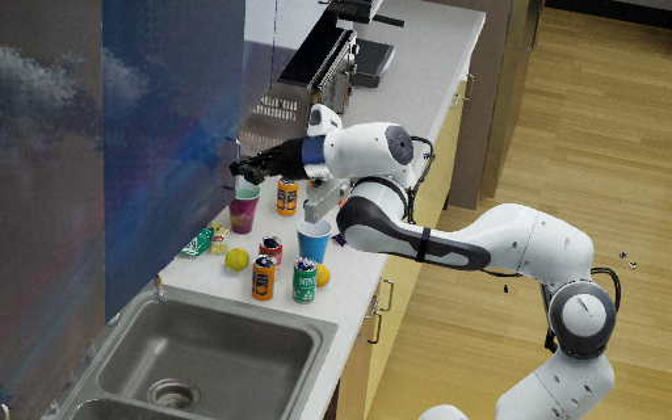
1. What's the range from the camera to the green can seen at (x=299, y=285), in m? Format: JSON
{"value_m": 3.11}
2. What's the camera depth reading for the point at (x=155, y=95), in m? Format: JSON
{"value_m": 2.03}
3. How far away from the viewer does the orange can seen at (x=259, y=285) sit, in m? Format: JSON
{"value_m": 3.11}
4. Please compare the cupboard door seen at (x=166, y=53) and the point at (x=340, y=99) and say which is nearer to the camera. Format: JSON
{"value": "cupboard door seen at (x=166, y=53)"}
5. How far into the scene is the point at (x=341, y=378), counting from the camera, in m? Format: JSON
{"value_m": 3.25}
